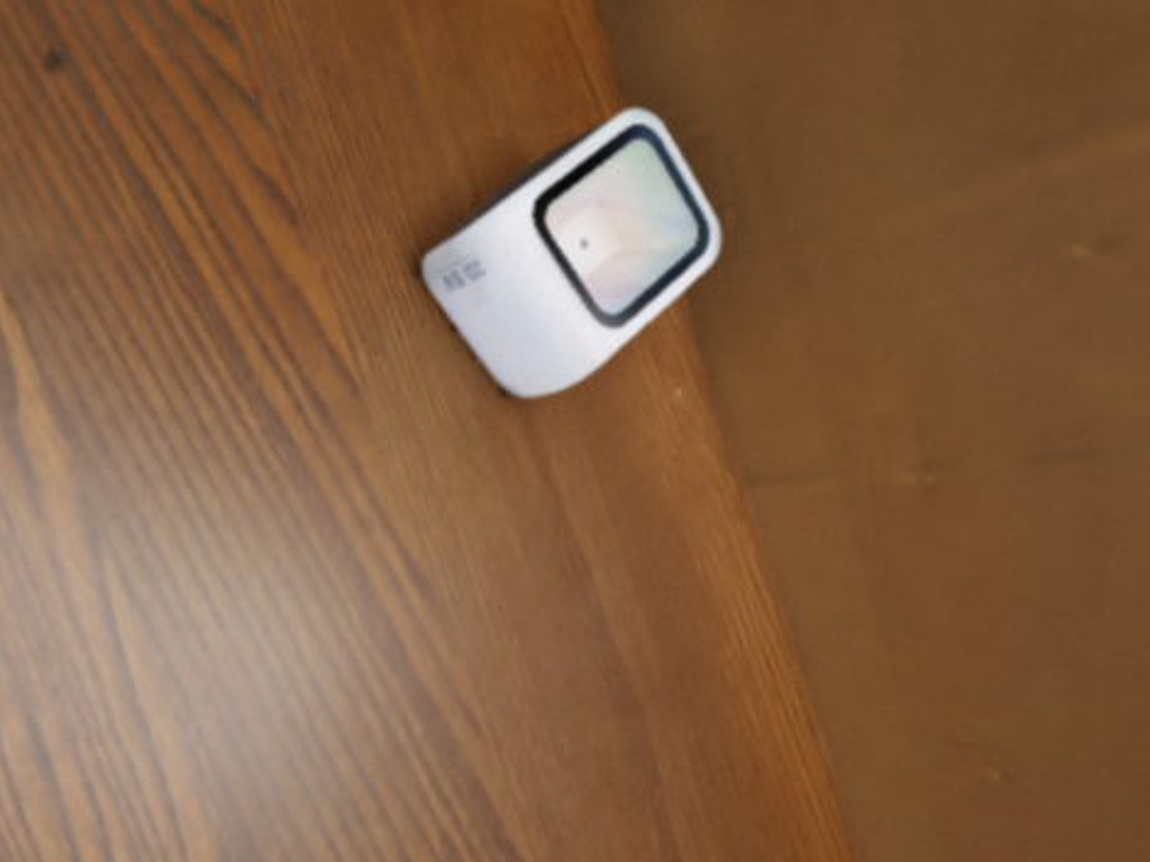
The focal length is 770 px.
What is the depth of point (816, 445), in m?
0.479
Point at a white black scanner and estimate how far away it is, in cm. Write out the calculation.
Pixel: (601, 282)
Opposite edges: (466, 339), (690, 171)
Apparent size = √((690 − 466)² + (339 − 171)²) = 280 px
Physical size ≈ 13.9 cm
Distance = focal length × physical size ÷ apparent size = 770 × 13.9 ÷ 280 = 38.2 cm
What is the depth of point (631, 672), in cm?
44.0
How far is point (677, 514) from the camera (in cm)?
48.3
